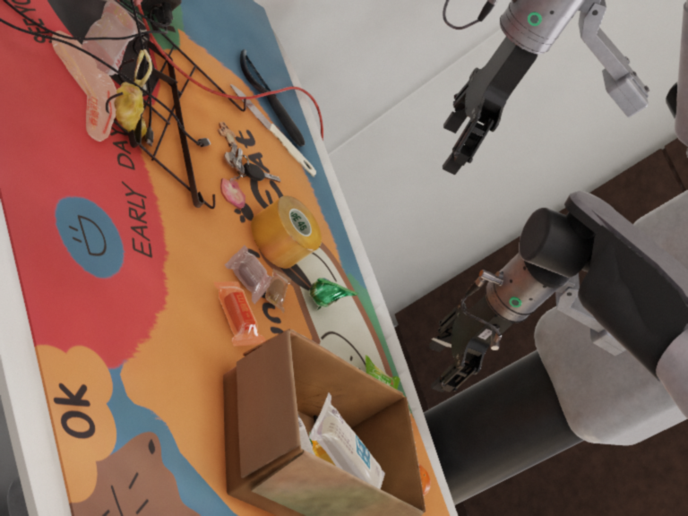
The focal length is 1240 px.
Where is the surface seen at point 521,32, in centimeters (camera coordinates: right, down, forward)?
(17.0, -21.5, 118.3)

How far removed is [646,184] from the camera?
2.719 meters

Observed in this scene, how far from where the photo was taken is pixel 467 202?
2.713 m

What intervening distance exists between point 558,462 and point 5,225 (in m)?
1.820

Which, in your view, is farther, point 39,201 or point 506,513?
point 506,513

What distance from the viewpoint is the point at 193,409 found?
1239mm

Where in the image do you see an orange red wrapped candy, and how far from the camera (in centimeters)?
(227,291), 135.5 centimeters

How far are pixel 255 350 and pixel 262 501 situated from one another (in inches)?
6.03

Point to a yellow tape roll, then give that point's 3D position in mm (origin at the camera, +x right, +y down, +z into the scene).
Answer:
[300, 235], at (-52, -27, 1477)

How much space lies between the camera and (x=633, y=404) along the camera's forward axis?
1.457m

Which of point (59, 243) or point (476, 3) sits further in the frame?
point (476, 3)

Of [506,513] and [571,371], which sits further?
[506,513]

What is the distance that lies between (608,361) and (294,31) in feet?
2.727

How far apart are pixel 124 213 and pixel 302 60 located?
84.8 cm

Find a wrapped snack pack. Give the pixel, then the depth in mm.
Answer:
[334,429], 1247 mm

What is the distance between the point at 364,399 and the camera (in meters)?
1.365

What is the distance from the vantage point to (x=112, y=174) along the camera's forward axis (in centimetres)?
133.3

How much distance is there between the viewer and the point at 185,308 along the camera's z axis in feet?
4.306

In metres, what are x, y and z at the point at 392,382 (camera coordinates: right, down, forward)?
(0.060, 0.152, 1.516)

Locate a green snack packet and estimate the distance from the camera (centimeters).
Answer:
(318, 291), 149.2 centimeters

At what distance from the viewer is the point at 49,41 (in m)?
1.367
